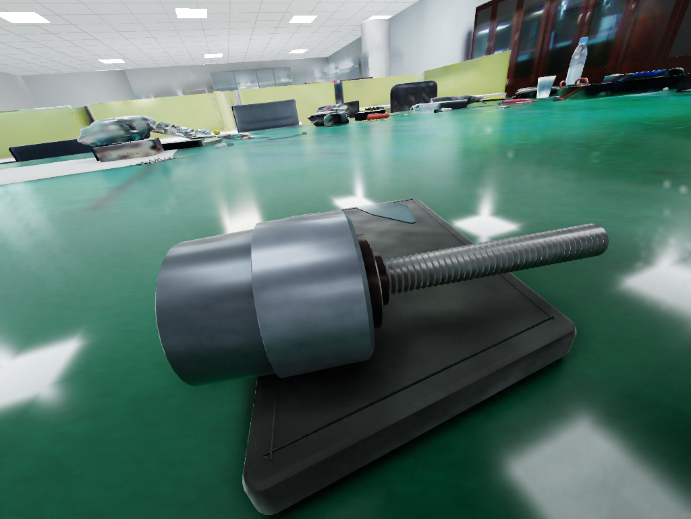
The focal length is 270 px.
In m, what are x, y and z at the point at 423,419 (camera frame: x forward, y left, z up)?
(0.052, -0.015, -0.030)

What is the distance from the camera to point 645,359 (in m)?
0.066

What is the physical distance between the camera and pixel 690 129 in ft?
0.985

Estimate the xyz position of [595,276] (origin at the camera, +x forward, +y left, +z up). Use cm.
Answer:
(9.5, -8.7, -0.6)

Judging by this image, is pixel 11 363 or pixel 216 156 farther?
pixel 216 156

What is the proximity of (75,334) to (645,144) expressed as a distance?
43.9 centimetres

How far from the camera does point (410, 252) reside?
10.1 cm

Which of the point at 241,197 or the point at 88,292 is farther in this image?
the point at 241,197

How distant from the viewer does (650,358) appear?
0.216 feet

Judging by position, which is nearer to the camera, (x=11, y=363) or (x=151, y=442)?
(x=151, y=442)

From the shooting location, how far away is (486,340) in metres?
0.062

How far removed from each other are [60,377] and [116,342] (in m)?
0.015

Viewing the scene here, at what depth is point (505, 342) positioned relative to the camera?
0.200ft

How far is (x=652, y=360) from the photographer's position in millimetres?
65

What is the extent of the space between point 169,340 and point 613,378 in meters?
0.093

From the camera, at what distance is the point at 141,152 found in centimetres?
66.1

